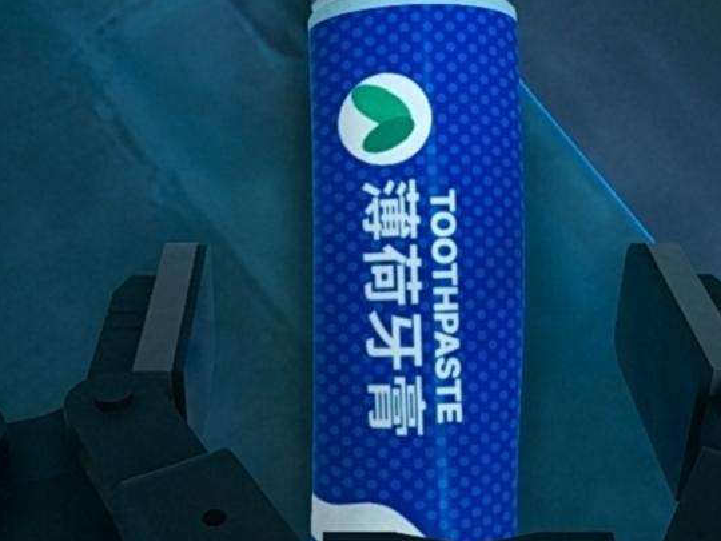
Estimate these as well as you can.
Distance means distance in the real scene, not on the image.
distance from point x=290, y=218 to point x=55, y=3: 0.063 meters
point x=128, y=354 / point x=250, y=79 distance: 0.085 meters
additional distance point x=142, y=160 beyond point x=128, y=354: 0.065 meters
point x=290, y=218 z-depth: 0.222 meters
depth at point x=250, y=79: 0.225 meters
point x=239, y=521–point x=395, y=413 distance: 0.076 meters
